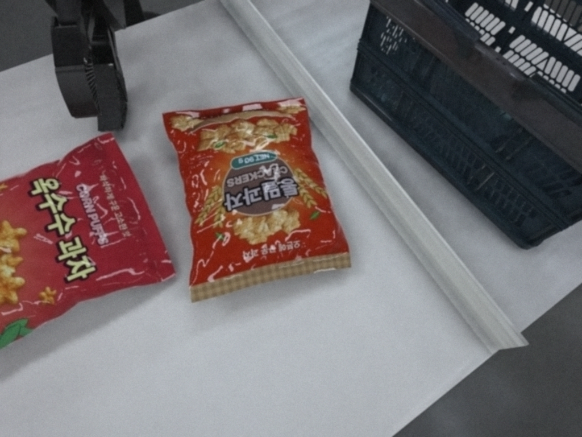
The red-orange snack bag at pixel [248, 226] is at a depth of thirty-five centimetres.
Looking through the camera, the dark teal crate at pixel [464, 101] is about thirty-seven centimetres away.
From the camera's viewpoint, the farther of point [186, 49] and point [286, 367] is point [186, 49].
